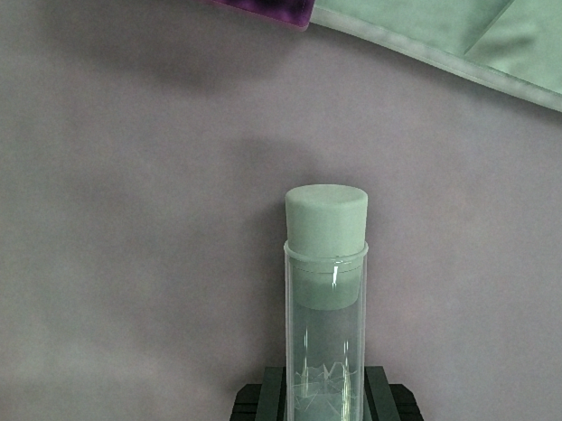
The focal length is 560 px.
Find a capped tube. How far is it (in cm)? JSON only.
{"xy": [325, 291], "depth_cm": 13.0}
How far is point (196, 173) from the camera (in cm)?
15.3
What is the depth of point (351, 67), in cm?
14.8
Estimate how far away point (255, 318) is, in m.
0.162
